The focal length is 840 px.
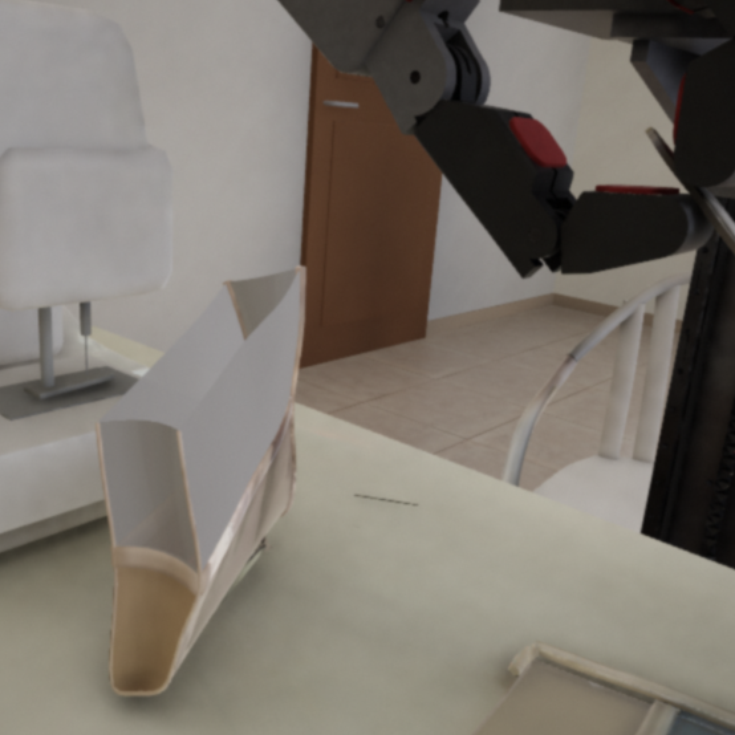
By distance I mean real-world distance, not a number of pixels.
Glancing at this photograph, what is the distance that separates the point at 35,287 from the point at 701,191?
11.95 inches

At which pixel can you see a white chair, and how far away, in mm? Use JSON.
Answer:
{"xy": [577, 484], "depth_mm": 1417}

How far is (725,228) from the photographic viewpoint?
333 millimetres

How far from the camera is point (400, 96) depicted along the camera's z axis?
1.311 ft

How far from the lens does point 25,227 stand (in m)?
0.396

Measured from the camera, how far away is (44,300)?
416mm

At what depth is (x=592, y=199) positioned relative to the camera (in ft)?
1.162

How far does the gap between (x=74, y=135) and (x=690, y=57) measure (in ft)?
1.527

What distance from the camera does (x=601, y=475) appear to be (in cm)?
145.7

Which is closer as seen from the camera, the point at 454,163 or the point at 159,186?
the point at 454,163

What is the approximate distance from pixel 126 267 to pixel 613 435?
1.235 m

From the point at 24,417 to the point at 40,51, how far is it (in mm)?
183

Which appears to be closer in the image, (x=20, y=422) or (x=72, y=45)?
(x=72, y=45)

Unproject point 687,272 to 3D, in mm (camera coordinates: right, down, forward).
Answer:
(544, -161, 1430)

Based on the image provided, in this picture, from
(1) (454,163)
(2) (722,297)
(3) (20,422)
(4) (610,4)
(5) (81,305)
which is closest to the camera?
(1) (454,163)

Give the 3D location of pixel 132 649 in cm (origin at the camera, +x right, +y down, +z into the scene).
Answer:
(-9.6, 11.5, 34.0)

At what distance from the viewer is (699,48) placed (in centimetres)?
60.5

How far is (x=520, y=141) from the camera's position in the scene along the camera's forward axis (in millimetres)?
371
